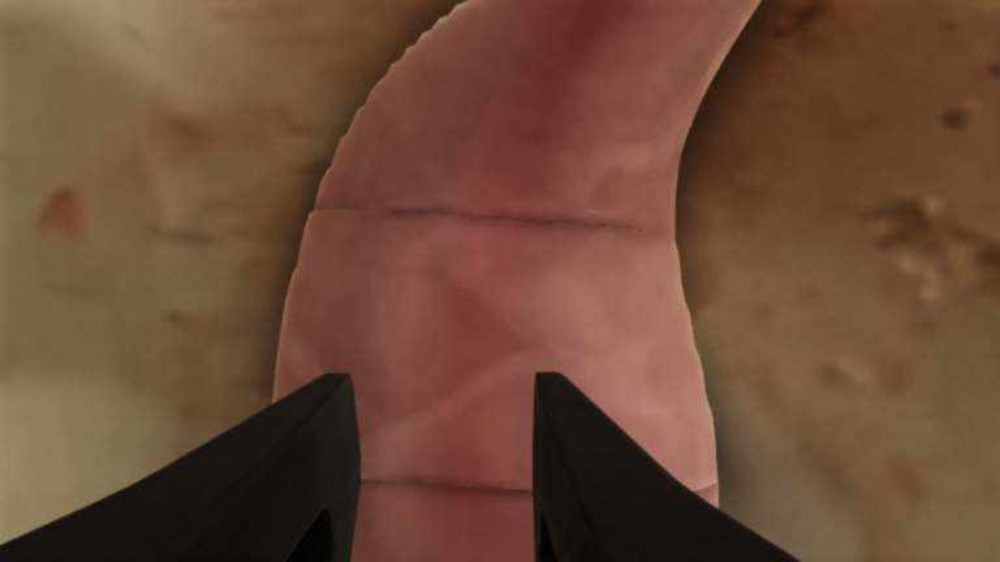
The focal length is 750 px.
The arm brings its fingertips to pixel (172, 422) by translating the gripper 64 mm to the left, 48 mm down and 60 mm forward.
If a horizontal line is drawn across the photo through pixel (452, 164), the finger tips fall below it.
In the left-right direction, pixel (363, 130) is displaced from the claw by 19 mm to the left.
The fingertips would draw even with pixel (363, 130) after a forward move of 65 mm.
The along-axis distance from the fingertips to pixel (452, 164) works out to 54 mm.
